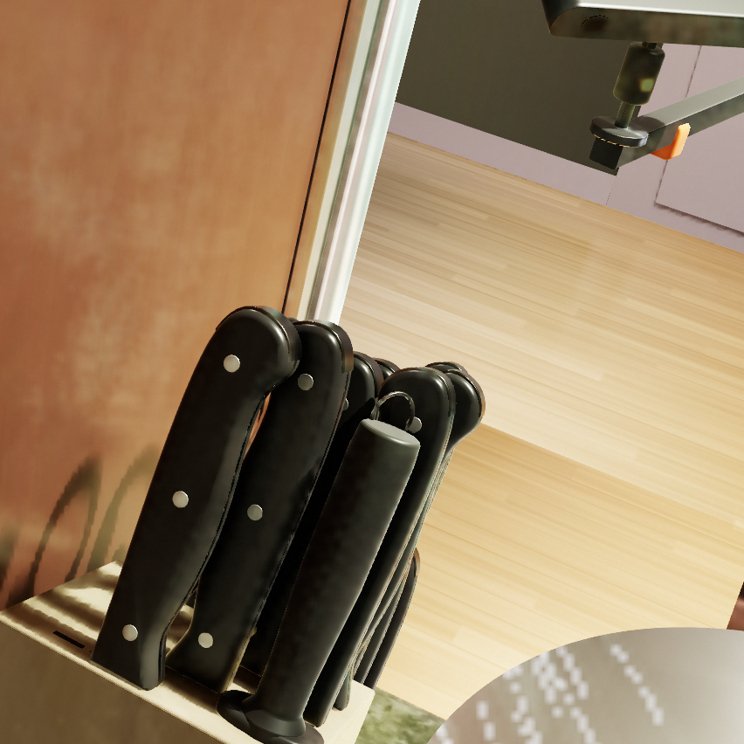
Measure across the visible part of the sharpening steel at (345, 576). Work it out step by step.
True span ~ 10.4 cm
Endpoints: (261, 742), (416, 439)
Apparent span = sqrt((416 - 261)**2 + (742 - 439)**2) = 340 px
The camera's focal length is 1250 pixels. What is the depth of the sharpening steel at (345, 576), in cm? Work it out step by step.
Distance from the camera = focal length * true span / apparent span = 1250 * 10.4 / 340 = 38.2 cm
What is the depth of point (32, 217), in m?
0.341
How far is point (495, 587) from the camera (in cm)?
226.2
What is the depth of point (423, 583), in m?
2.233
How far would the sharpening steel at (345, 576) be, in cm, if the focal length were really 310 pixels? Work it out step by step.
Distance from the camera = focal length * true span / apparent span = 310 * 10.4 / 340 = 9.5 cm
